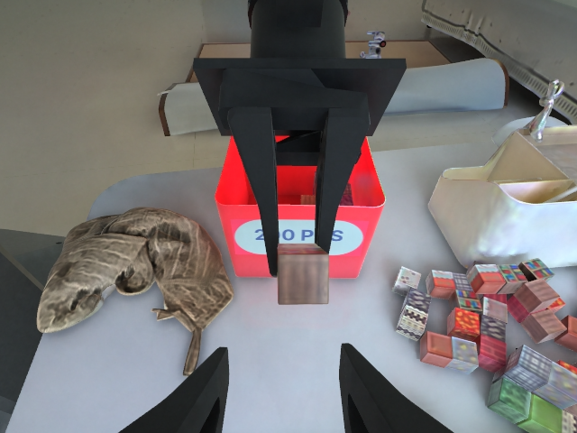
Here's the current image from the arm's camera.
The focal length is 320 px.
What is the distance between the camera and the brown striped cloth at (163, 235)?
about 34.1 centimetres
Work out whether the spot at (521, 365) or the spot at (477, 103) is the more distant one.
the spot at (477, 103)
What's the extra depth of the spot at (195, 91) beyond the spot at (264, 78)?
about 147.4 centimetres
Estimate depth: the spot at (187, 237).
about 35.0 centimetres
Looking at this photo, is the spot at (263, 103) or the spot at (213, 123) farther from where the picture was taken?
the spot at (213, 123)
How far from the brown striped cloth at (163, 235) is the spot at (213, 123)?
about 128.1 centimetres
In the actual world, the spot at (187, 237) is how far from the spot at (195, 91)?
about 148.6 centimetres
